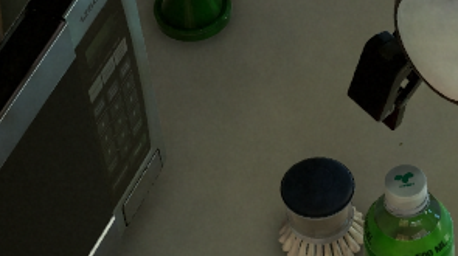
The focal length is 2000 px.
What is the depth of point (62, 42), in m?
1.385
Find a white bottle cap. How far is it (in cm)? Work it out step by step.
Location: (410, 185)
Endpoints: (405, 164), (405, 209)
Size in pixels = 209 - 164 = 45 px
Physical size ≈ 3.2 cm
Depth = focal length * physical size / size in pixels = 2000 * 3.2 / 45 = 142.2 cm
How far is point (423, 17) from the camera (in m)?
0.978
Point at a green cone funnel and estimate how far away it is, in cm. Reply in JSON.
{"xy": [202, 16], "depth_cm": 175.7}
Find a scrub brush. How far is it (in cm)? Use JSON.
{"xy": [337, 233], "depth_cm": 158.2}
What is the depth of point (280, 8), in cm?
178.3
